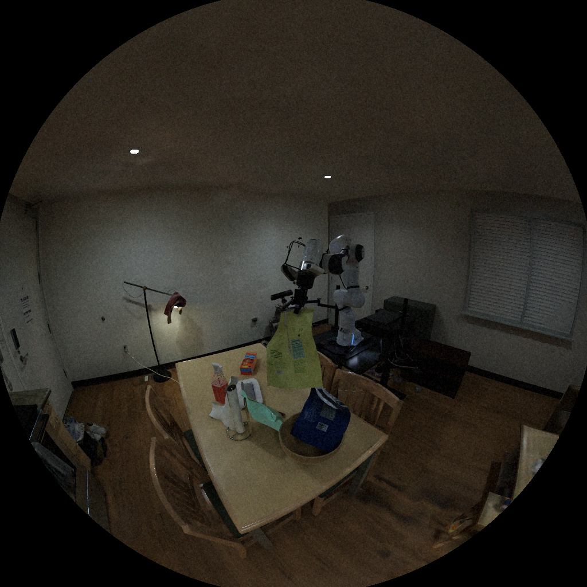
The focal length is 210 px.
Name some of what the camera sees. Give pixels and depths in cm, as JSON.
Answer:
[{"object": "dark blue snack bag", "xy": [321, 426], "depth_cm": 71.9}, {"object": "yellow green snack bag", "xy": [298, 361], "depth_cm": 83.3}, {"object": "wooden chair", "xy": [157, 474], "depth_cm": 42.3}]

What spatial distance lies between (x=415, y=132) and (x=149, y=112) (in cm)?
168.8

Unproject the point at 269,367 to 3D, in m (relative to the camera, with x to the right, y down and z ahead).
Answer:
(-0.096, 0.291, 0.784)

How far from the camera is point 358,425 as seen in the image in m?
0.84

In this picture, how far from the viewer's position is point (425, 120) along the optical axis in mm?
787

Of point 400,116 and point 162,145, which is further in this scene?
point 162,145

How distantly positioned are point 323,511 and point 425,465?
34.60 inches

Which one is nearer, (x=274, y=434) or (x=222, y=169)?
(x=274, y=434)

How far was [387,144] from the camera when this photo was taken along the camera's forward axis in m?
1.24

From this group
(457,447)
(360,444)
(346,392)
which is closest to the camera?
(360,444)

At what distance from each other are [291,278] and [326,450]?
2.511 feet

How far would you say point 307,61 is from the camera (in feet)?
1.61

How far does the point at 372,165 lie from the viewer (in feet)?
5.67

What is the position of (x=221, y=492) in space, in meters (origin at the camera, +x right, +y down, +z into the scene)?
(-0.265, 0.731, 0.484)

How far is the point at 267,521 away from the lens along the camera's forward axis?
0.39m

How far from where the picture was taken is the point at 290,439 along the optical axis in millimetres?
750

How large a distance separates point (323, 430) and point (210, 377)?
33.82 inches

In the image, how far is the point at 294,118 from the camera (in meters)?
1.00
